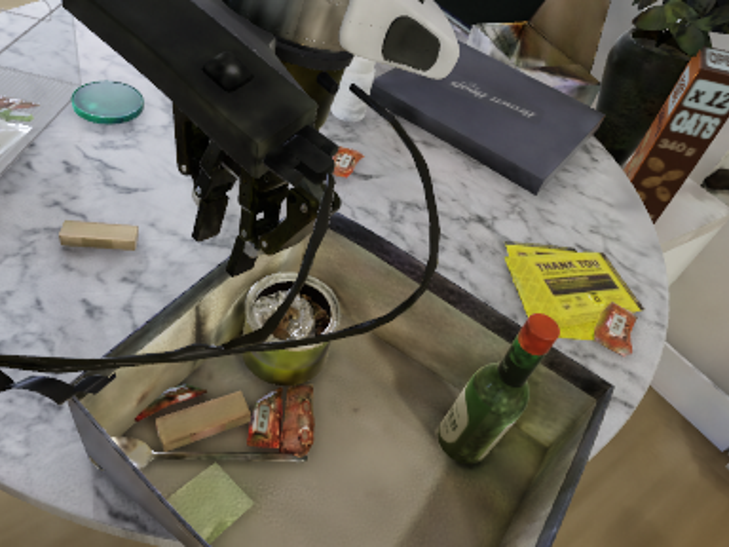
What distance is the green bottle at <460, 437> from the camera at, in inches? Roughly is fine. Answer in a sentence. -> In camera coordinates, the green bottle at <460, 437> has a depth of 19 in.
distance from camera to the yellow card packet at <551, 285>, in inches? Roughly is fine. Answer in a sentence. -> The yellow card packet at <551, 285> sits 28 in from the camera.
What's the depth of the wooden block at <221, 411> in this frame, in inches? Roughly is fine. Answer in a sentence. -> The camera sees the wooden block at <221, 411> at a depth of 19 in.
Check the photo: how much farther is the brown snack box at <691, 128> than the green lid at <116, 99>, in inches? Roughly is fine. Answer in a sentence. -> Compared with the green lid at <116, 99>, the brown snack box at <691, 128> is farther from the lens by 6 in.
From the camera, how far is the spot at pixel <562, 78>, in inches? Roughly is fine. Answer in a sentence. -> From the lens, the spot at pixel <562, 78> is about 45 in away.
Please tell me the depth of the spot at pixel <448, 369> as seen from the camera. [inches] Roughly is fine. Answer in a sentence. -> The spot at pixel <448, 369> appears at a camera distance of 22 in.
